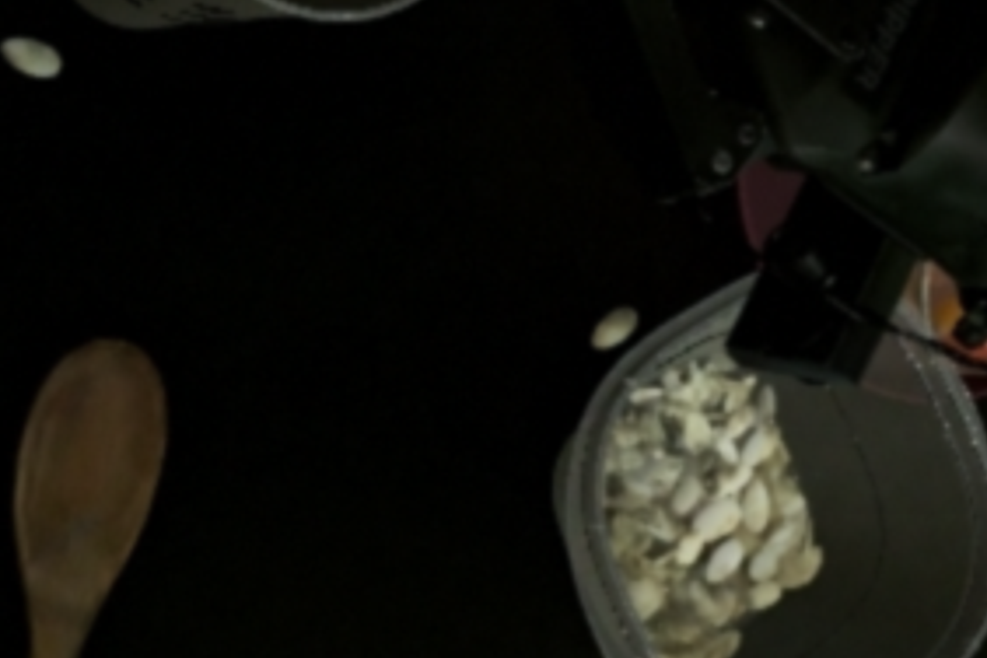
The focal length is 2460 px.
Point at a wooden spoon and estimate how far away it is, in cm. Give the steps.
Location: (110, 390)
Edges: (11, 489), (146, 516)
Span in the image = √((146 − 11)² + (516 − 489)²) = 138 px
Real span ≈ 4.5 cm
Depth = focal length × real span / span in the image = 2460 × 4.5 / 138 = 80.2 cm
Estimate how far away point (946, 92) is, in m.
0.59
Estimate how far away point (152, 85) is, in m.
0.84
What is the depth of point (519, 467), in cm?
89.4
